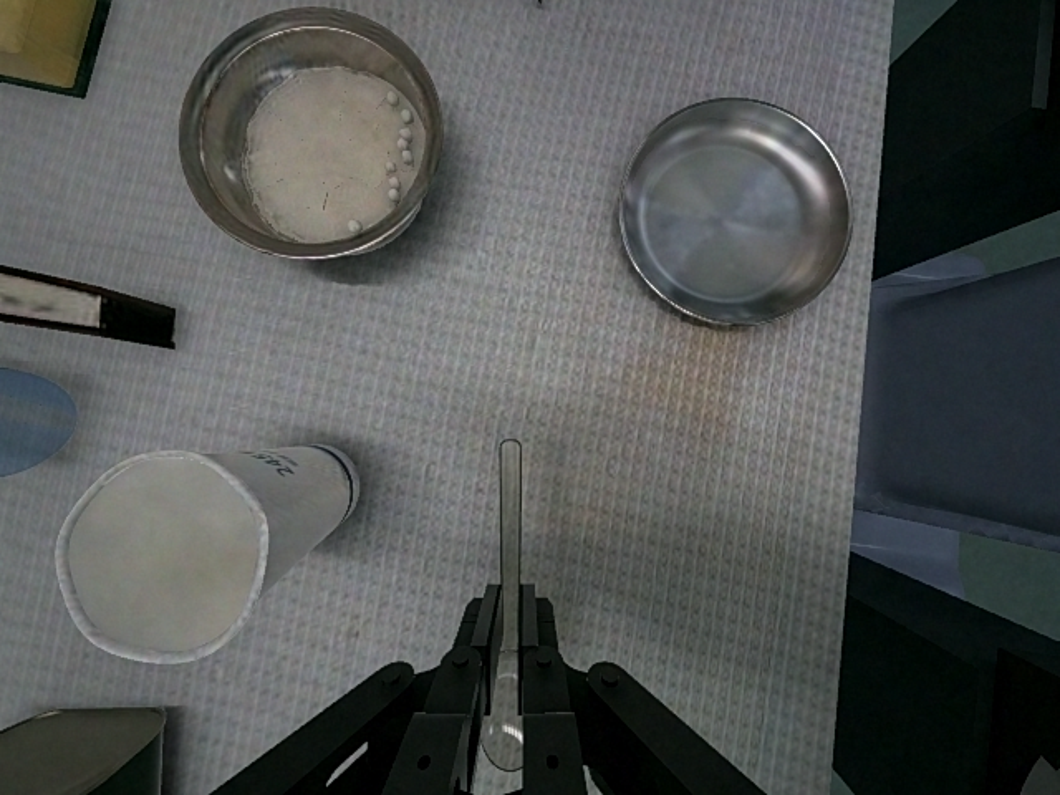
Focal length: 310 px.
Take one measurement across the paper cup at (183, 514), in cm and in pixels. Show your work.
True size ≈ 7.0 cm
Edges: (126, 459), (265, 592)
Apparent size = √((265 - 126)² + (592 - 459)²) = 192 px
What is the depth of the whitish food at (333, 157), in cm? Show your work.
True size ≈ 3.0 cm
Edges: (317, 180), (348, 139)
Apparent size = √((348 - 317)² + (180 - 139)²) = 51 px
Distance from the camera = focal length × true size / apparent size = 310 × 3.0 / 51 = 18.2 cm
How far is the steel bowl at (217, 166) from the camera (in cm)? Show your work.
True size ≈ 13.5 cm
Edges: (178, 133), (443, 133)
Apparent size = 443 - 178 = 265 px
Distance from the camera = focal length × true size / apparent size = 310 × 13.5 / 265 = 15.8 cm
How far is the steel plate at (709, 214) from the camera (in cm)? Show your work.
True size ≈ 14.0 cm
Edges: (618, 212), (852, 212)
Apparent size = 852 - 618 = 234 px
Distance from the camera = focal length × true size / apparent size = 310 × 14.0 / 234 = 18.5 cm
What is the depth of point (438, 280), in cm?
19.4
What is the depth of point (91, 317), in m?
0.16
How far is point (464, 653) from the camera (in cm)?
9.2
